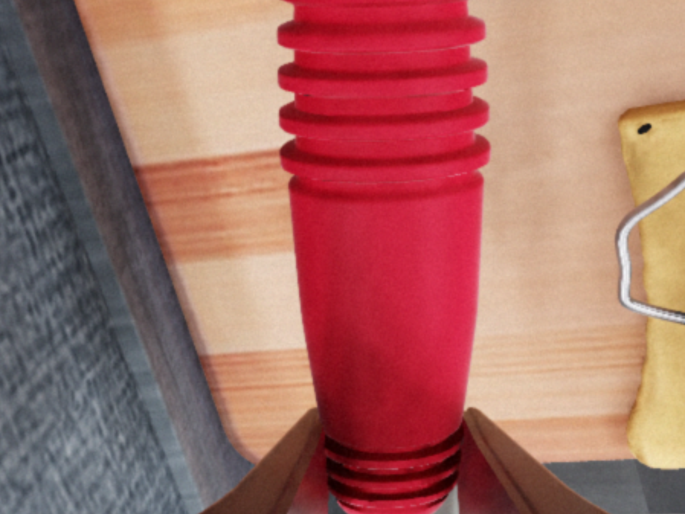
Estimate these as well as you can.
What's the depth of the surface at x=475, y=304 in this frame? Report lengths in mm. 90
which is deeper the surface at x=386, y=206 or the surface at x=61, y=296 surface at x=61, y=296
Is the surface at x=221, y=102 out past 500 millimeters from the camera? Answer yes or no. No
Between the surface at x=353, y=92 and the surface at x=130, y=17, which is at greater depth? surface at x=130, y=17
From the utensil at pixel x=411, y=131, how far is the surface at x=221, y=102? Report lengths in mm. 132
